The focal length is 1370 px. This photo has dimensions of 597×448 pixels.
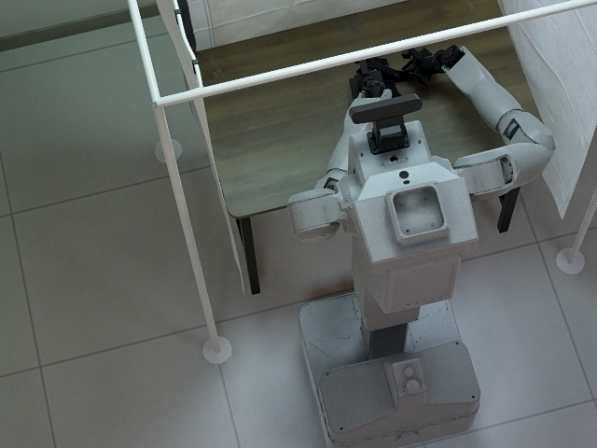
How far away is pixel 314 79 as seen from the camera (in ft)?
14.142

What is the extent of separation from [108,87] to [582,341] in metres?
1.982

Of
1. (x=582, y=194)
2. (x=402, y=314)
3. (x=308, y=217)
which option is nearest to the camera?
(x=308, y=217)

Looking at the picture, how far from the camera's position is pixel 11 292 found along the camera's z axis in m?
4.840

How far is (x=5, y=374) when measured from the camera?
4.717 meters

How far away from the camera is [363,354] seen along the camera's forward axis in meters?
4.450

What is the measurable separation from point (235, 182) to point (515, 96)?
0.915 metres

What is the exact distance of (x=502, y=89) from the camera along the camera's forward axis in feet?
12.923

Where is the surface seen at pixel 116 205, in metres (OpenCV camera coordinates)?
(-0.662, -0.066, 4.967)

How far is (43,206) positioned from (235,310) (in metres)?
0.816

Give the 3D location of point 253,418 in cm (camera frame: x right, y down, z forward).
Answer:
(-15.3, 65.9, 463.2)

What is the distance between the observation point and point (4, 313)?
480.9cm

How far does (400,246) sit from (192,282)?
5.782 feet

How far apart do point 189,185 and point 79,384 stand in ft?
2.727

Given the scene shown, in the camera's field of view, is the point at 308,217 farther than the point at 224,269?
No

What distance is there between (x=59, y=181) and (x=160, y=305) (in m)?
0.627

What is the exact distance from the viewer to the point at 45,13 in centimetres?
511.4

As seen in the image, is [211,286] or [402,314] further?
[211,286]

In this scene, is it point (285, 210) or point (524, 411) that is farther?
point (285, 210)

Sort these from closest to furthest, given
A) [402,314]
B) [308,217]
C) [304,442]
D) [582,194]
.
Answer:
[308,217] < [402,314] < [304,442] < [582,194]

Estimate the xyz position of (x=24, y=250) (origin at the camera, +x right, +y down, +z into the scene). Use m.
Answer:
(-0.982, 0.095, 4.904)

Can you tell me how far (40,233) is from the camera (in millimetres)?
4930

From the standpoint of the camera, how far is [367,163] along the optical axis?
132.07 inches
